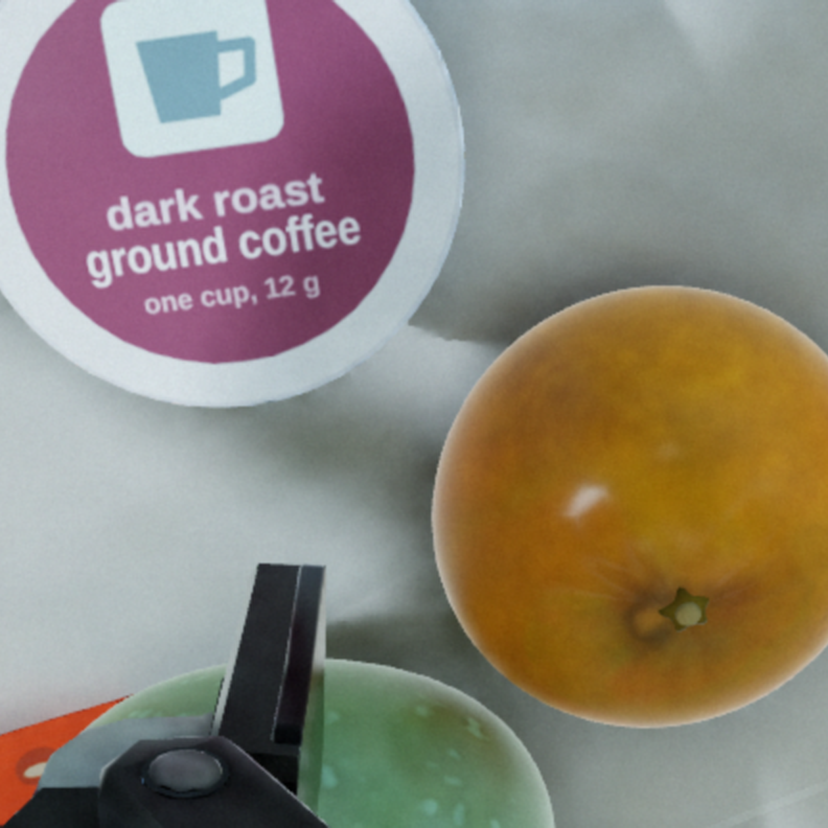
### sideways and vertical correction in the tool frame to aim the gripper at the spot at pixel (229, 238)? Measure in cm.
4.6 cm left / 3.8 cm up

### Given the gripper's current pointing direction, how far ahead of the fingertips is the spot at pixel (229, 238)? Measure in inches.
0.5 in

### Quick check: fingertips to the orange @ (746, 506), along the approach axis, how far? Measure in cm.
1.2 cm

